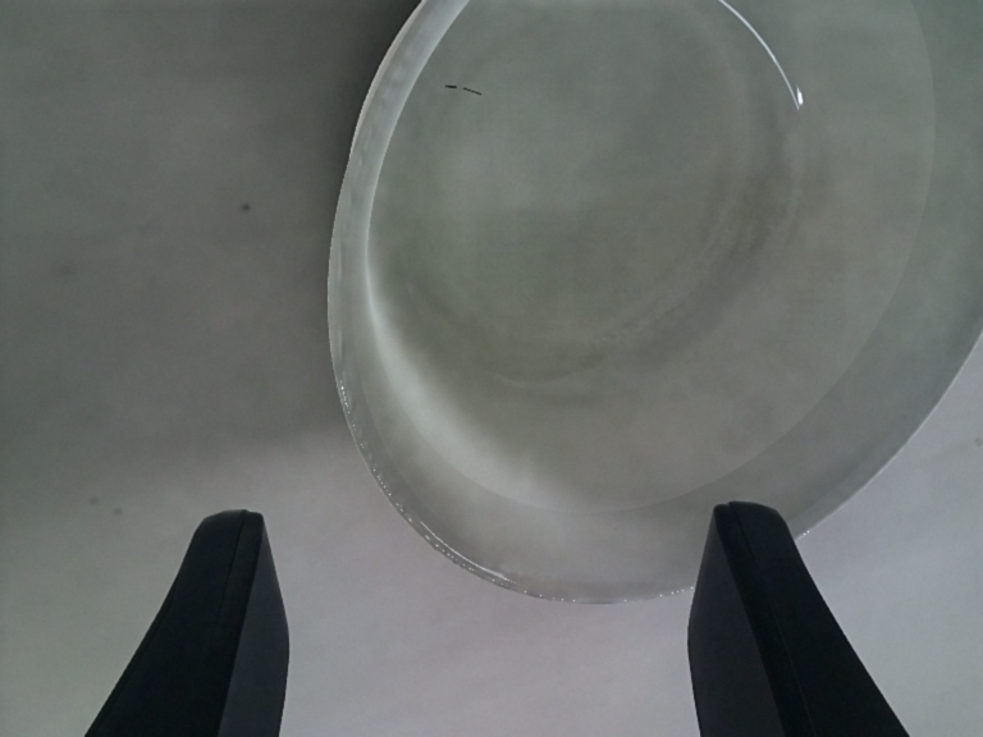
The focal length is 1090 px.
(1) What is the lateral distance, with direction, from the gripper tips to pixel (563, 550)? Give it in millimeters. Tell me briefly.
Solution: For pixel (563, 550): 12 mm right.
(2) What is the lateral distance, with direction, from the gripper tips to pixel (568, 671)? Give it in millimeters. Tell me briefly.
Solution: For pixel (568, 671): 19 mm right.
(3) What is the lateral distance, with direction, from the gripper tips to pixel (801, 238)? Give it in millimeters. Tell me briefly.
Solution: For pixel (801, 238): 63 mm right.
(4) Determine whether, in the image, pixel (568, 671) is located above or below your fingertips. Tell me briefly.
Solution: In the image, pixel (568, 671) is below the fingertips.
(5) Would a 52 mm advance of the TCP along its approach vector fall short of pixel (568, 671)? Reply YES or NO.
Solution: YES
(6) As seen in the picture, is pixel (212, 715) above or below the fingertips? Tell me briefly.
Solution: In the picture, pixel (212, 715) is below the fingertips.
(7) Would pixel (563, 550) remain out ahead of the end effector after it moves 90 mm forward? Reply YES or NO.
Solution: NO
